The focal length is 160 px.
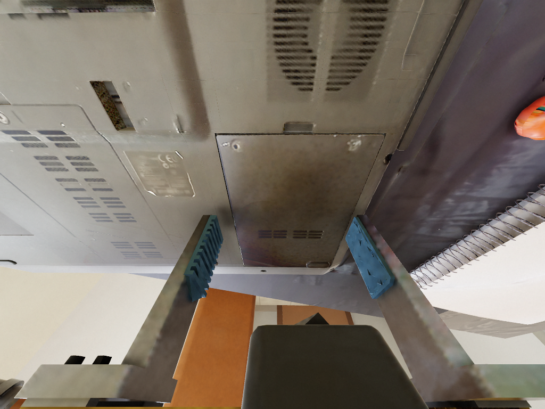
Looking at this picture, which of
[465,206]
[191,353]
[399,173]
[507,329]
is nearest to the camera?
[399,173]

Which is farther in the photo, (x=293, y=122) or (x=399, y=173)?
(x=399, y=173)

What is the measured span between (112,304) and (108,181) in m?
0.72

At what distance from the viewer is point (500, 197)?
152 mm

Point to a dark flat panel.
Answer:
(290,176)

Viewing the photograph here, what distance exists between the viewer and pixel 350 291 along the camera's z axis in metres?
0.27

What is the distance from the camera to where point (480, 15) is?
83 mm

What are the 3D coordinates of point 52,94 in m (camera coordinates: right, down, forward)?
(-0.095, -0.048, 0.070)

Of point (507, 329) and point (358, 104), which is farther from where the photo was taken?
point (507, 329)

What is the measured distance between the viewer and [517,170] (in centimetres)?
13.5

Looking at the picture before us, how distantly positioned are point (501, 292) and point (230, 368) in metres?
0.44

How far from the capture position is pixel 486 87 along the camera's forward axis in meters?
0.10

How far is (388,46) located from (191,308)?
14.0 centimetres

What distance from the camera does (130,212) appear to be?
0.12 meters

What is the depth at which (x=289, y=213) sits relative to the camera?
116 millimetres

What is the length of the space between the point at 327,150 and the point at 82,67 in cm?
11.0

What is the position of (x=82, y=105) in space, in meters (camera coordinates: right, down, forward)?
(-0.085, -0.044, 0.073)

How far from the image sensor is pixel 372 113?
0.250 feet
